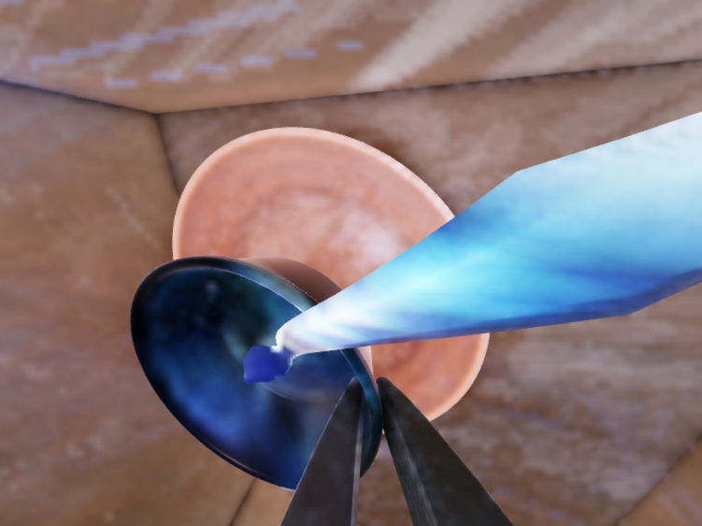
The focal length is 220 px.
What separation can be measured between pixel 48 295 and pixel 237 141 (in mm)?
125

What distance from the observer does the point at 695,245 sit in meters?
0.017

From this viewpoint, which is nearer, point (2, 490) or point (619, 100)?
point (619, 100)

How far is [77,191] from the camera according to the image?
0.118 meters

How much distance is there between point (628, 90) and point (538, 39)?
5.1cm

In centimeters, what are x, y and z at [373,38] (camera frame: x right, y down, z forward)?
(0.7, -6.4, 6.2)

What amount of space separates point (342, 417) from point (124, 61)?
0.142m

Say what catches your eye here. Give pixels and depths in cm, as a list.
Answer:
- blue utensil (548,231): 2.2 cm

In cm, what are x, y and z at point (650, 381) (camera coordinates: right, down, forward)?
(15.4, 6.1, 11.3)

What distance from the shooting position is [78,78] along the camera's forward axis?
0.298 feet

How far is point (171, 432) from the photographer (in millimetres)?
185

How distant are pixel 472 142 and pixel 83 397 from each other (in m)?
0.253

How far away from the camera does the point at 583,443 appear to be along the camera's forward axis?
138mm

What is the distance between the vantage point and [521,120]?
0.301 feet

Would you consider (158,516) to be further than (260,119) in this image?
Yes

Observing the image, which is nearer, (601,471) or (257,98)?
(257,98)

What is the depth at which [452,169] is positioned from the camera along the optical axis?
106 mm

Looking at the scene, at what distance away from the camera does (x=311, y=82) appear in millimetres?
93
